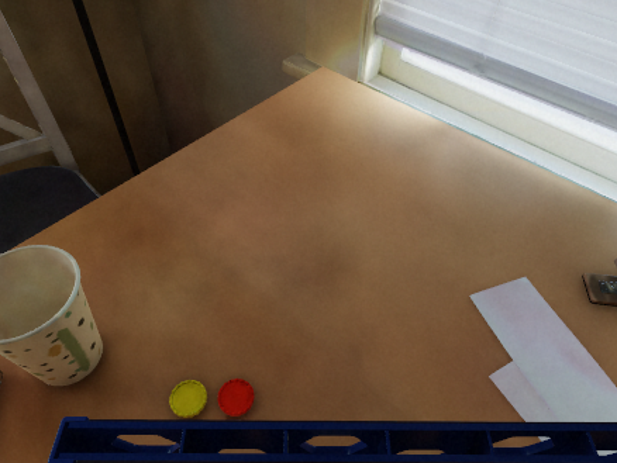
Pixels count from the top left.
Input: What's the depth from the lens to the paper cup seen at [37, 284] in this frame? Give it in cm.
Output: 40.3 cm
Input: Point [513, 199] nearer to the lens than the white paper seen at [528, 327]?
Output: no
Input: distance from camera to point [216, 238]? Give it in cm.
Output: 53.1 cm
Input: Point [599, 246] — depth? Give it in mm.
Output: 536 mm
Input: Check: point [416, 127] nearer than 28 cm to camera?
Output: no
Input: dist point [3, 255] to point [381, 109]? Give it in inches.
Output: 20.9 in
